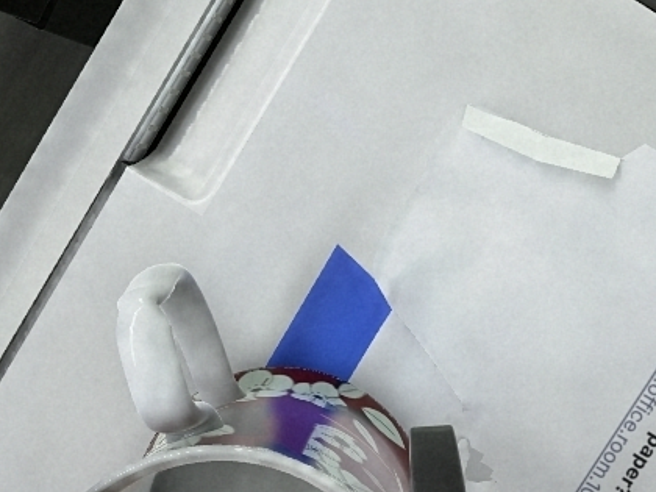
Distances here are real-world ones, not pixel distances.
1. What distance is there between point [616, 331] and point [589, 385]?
1.8 centimeters.
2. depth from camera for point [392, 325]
29.9 centimeters.
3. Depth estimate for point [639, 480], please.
29.5 centimeters.
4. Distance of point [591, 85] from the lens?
28.8 centimeters.
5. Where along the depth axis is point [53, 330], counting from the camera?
30.8 centimeters.
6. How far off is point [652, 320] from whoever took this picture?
29.1 centimeters.
